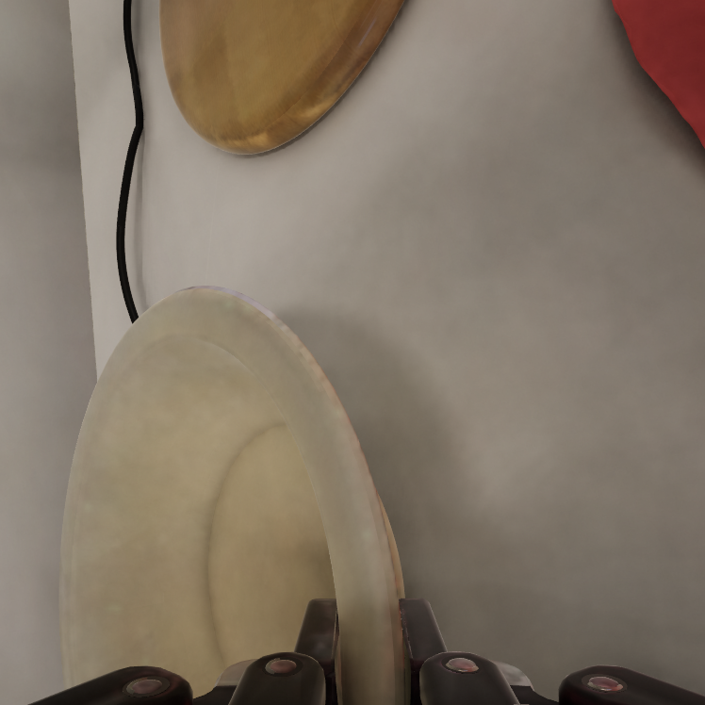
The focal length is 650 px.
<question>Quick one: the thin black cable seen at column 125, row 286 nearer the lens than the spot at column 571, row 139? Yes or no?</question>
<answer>no</answer>
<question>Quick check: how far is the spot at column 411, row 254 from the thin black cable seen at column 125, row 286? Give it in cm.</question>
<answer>16.9 centimetres</answer>
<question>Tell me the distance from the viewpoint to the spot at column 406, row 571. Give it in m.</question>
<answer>0.175 metres</answer>
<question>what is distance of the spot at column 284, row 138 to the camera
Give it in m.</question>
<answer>0.221 metres</answer>
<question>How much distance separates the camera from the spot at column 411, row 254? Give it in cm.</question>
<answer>17.9 centimetres</answer>
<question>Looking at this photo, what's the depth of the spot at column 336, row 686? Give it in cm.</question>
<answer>10.1 centimetres</answer>
